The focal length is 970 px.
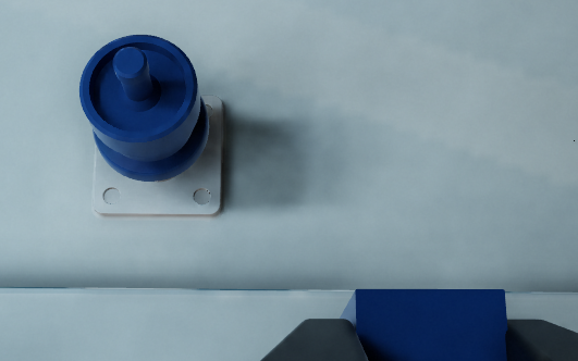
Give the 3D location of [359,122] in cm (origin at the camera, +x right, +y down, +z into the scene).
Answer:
(1.0, -0.8, 13.8)

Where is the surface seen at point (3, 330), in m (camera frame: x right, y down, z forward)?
(-0.036, 0.019, 0.119)

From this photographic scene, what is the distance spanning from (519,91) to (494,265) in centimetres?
2.6

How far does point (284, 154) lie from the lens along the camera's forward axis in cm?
13.6

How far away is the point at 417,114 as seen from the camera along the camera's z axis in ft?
0.454

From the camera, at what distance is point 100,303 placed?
12.1cm

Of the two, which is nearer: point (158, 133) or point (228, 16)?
point (158, 133)

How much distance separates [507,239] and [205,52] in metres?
0.050

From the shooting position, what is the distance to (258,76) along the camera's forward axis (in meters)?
0.139

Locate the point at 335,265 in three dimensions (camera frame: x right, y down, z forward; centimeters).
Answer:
(0.6, 1.2, 13.2)

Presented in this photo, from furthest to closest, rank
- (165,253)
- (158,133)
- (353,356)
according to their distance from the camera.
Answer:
(165,253)
(158,133)
(353,356)

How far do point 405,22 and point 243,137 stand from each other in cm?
3.0

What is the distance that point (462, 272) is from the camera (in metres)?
0.132

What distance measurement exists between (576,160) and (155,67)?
6.2 cm

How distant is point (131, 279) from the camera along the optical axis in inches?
5.13

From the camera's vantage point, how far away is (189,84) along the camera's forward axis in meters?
0.111

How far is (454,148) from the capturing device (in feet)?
0.449

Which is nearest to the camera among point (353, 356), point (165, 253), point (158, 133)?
point (353, 356)

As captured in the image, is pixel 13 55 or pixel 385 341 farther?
pixel 13 55

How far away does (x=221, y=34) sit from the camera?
14.1 cm

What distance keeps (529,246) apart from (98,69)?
0.206 feet

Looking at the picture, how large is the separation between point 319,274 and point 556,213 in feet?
0.111

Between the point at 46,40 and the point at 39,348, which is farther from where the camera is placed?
the point at 46,40
